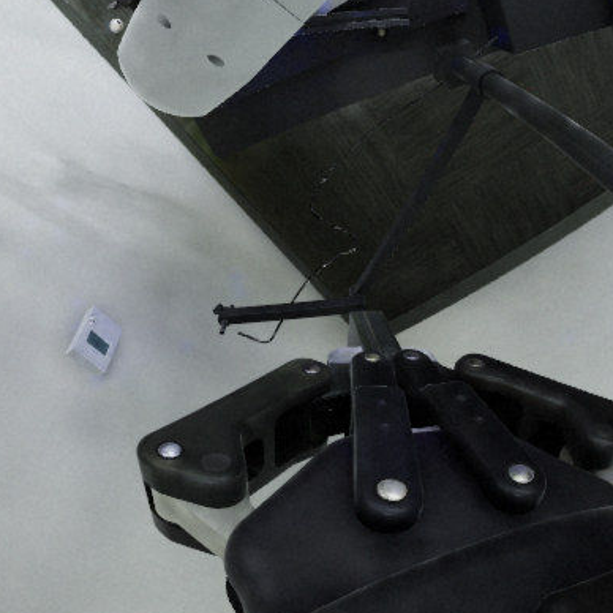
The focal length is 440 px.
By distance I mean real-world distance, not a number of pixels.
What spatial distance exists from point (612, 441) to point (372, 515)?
63mm

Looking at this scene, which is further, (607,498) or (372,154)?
(372,154)

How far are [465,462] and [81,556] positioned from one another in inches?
26.27

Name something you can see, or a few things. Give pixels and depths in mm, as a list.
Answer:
- white rectangular box (100, 349): 731 mm

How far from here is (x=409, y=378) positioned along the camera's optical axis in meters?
0.117

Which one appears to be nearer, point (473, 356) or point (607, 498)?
point (607, 498)

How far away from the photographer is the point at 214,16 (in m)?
0.232

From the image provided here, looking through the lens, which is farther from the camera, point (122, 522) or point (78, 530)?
point (122, 522)

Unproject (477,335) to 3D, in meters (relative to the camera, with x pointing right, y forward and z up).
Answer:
(0.746, 1.824, -0.142)

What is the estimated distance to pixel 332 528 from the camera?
72 mm

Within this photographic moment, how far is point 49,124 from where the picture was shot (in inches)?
34.06

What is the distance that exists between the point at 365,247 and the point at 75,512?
5.202ft

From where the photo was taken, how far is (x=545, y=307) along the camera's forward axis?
5.487ft

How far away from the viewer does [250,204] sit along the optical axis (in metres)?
1.727

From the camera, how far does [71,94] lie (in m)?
0.986

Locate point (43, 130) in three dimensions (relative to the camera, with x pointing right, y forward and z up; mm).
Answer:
(-617, 838, 398)

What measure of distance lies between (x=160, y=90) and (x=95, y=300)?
63.3cm

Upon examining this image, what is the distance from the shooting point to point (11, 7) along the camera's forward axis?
0.853 m
